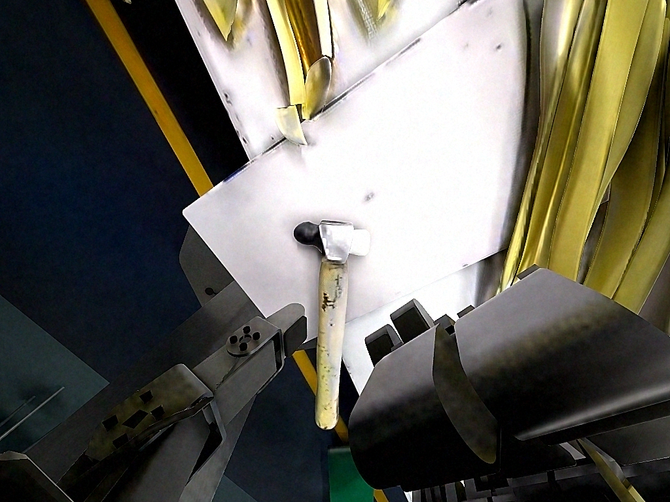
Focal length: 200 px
- Could you estimate how far the hammer near (330, 278) is from the camera? [inches] Roughly is fine. Spell it out.
- eight inches
- Could you estimate how far the palm leaf strips near (582, 182) is from the camera? [inches] Roughly is fine. Spell it out.
- six inches
- Could you estimate how far pixel (26, 146) is from the camera? [inches] Roughly is fine. Spell it out.
- thirty-seven inches
